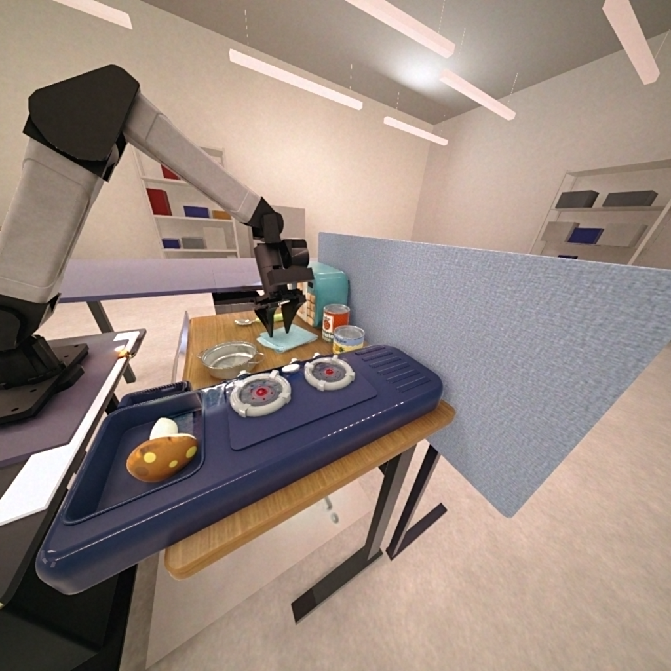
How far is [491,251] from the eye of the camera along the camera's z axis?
0.280m

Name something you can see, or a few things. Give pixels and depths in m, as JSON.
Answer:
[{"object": "dark blue toy stove", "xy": [274, 439], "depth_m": 0.243}, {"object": "light blue folded towel", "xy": [292, 339], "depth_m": 0.530}, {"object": "metal pot", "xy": [217, 358], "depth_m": 0.445}, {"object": "tomato sauce can", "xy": [341, 314], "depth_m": 0.503}, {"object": "toy mushroom", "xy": [149, 464], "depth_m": 0.204}]

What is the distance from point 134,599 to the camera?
58.1cm

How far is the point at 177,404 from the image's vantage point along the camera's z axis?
0.969ft

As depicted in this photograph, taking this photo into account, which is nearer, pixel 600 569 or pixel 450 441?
pixel 450 441

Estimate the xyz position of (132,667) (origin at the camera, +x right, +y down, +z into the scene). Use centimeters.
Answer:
(-47.6, 77.9, 49.4)

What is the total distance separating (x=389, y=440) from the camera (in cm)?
30.0

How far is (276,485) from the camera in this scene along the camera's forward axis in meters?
0.228

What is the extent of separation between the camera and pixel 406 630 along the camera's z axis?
56.3 centimetres

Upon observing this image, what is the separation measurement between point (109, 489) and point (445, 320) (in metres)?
0.477

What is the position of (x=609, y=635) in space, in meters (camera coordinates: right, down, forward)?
(0.748, 0.820, 0.575)

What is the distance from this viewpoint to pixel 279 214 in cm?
43.1

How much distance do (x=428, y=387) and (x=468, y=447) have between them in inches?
5.23

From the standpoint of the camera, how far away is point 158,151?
1.005 feet

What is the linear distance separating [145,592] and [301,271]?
98.7 centimetres

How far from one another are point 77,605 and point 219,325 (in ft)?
1.899

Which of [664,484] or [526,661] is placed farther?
[664,484]

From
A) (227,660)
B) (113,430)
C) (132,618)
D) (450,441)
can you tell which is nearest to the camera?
(113,430)
